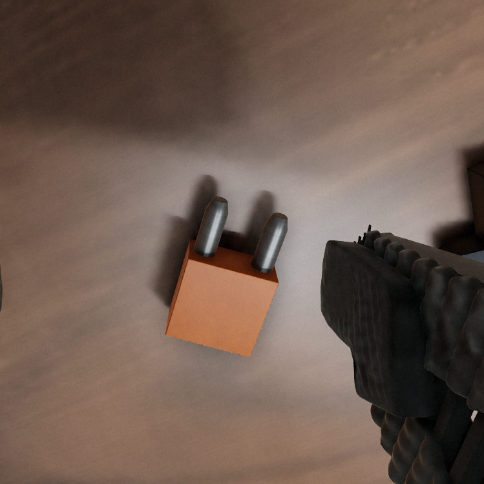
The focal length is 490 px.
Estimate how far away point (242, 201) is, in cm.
12.0
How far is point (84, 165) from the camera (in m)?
0.120
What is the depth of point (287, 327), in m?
0.132
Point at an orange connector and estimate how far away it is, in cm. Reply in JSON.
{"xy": [200, 305], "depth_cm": 11.7}
